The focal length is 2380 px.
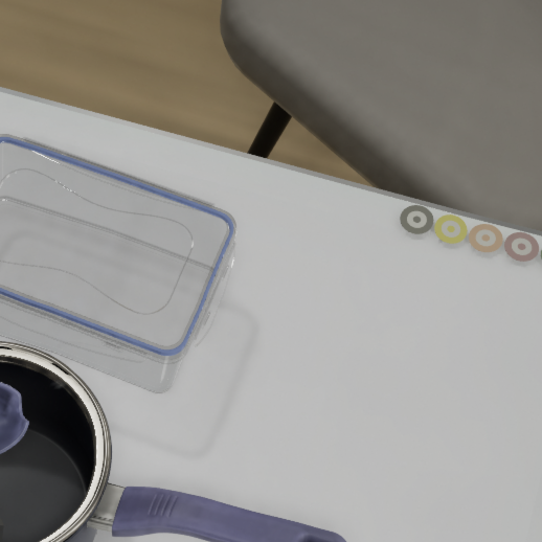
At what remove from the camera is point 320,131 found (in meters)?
2.24

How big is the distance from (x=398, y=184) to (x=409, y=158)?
32 millimetres

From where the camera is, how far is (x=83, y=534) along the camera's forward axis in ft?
5.17

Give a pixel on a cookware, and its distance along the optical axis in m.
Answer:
(21, 437), 1.519 m

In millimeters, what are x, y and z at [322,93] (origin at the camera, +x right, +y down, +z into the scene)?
(48, -164, 2207)

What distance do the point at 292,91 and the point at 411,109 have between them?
0.12 metres

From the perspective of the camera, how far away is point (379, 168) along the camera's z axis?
2200mm

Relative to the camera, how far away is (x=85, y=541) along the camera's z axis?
1.59 meters

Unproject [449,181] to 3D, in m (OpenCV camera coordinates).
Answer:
(0.162, -0.081, 2.158)

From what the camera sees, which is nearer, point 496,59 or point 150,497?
point 150,497

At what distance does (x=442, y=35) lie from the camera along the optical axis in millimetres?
2234

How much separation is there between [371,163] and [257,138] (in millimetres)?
294

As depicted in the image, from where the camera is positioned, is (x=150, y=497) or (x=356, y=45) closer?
(x=150, y=497)

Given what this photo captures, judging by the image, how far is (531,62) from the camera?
2227 mm

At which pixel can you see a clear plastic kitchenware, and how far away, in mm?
[134, 252], 1673 mm

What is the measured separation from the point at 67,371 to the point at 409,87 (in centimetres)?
70.2

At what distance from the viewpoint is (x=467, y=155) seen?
216.8 cm

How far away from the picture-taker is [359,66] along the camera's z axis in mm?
2212
